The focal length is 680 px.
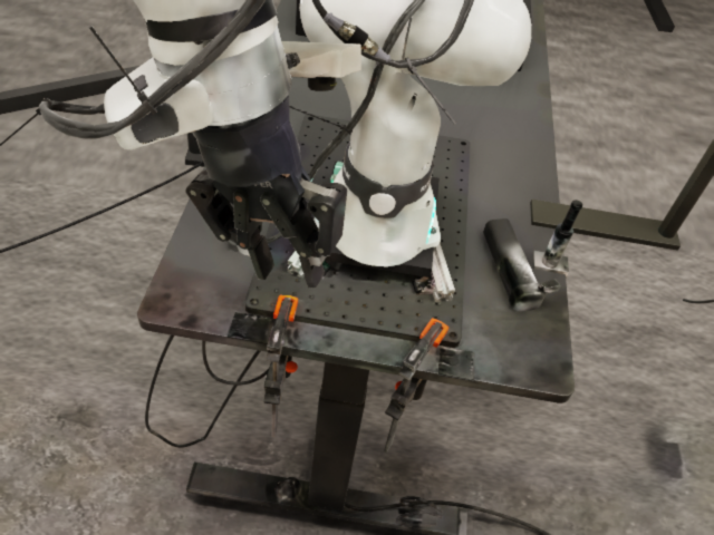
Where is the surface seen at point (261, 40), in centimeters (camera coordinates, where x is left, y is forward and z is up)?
(6.2, 44.1, 14.7)

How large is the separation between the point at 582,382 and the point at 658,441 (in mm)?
238

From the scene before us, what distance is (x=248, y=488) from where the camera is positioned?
1.517m

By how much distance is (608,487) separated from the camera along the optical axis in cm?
169.5

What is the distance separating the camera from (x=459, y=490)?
165.0 centimetres

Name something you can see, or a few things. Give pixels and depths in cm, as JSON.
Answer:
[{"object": "elongated dark box", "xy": [500, 235], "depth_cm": 105.1}]

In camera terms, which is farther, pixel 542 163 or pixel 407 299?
pixel 542 163

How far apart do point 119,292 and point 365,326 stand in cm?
121.9

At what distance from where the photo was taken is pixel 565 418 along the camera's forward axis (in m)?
1.814

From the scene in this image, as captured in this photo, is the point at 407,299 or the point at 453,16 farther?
the point at 407,299

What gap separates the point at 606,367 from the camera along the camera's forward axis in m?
1.939

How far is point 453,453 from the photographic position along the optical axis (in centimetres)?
171.5

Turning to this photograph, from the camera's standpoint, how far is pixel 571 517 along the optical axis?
163.4 centimetres

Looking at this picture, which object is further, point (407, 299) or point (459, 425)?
point (459, 425)

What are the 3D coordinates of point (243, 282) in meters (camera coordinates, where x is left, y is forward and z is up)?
(0.163, 0.984, -0.022)

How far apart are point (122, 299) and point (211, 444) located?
0.530 metres

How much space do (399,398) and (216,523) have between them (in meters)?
0.827

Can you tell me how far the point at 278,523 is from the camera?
1.556 meters
